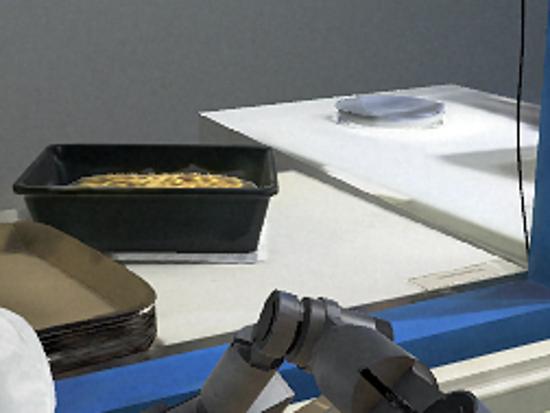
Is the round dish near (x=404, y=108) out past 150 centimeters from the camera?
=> yep
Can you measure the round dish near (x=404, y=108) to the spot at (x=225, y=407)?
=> 195 centimeters
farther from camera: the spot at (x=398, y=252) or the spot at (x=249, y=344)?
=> the spot at (x=398, y=252)
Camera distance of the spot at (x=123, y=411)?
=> 129 centimeters
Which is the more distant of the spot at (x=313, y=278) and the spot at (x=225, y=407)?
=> the spot at (x=313, y=278)
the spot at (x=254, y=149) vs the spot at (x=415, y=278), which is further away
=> the spot at (x=254, y=149)
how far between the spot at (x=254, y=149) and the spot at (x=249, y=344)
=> 108 centimeters
